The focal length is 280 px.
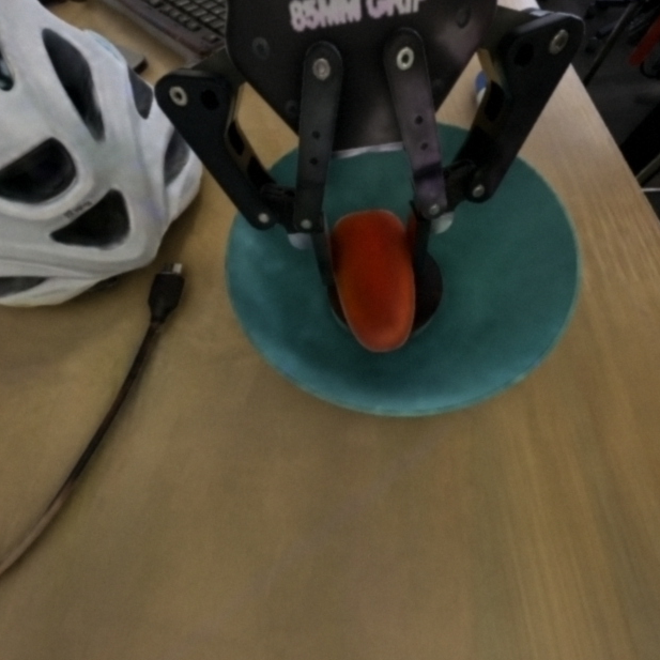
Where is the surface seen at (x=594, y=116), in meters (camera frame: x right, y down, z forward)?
(0.237, -0.192, 0.220)

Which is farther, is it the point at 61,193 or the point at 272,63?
the point at 61,193

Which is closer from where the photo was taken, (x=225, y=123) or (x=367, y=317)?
(x=225, y=123)

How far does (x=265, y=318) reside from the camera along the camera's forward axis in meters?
0.16

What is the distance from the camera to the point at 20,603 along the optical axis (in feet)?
0.57

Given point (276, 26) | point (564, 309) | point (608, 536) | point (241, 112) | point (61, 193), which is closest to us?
point (276, 26)

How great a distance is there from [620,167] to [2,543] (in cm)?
50.0

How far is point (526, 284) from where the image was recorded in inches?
5.73

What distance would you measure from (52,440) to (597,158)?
457 millimetres

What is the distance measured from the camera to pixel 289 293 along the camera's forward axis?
7.52 inches

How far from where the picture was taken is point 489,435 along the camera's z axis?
16.1 cm

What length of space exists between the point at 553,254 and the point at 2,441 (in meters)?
0.36

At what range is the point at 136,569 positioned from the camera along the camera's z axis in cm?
17.0

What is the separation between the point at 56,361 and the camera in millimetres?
221

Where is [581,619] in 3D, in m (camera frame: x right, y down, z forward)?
(0.122, 0.138, 0.132)

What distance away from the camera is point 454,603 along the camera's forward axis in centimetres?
14.2

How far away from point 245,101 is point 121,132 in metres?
0.18

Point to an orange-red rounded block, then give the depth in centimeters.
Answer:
(388, 313), 13.9 centimeters

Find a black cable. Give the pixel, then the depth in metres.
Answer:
(158,301), 0.209 metres
